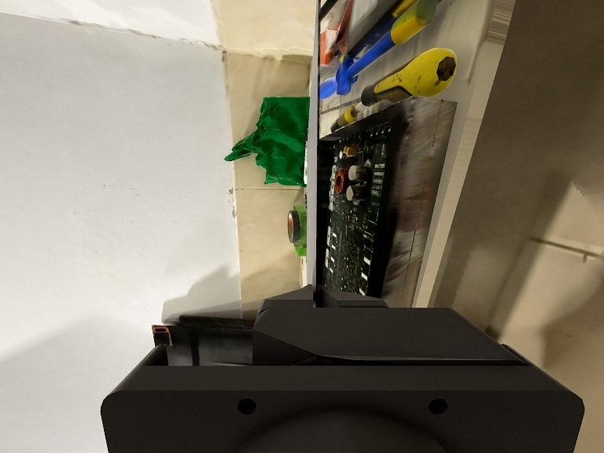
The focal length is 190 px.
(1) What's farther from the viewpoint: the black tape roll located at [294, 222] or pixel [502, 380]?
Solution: The black tape roll located at [294, 222].
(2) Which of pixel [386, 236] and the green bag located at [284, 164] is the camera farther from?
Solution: The green bag located at [284, 164].
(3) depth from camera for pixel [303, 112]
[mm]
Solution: 528 mm.
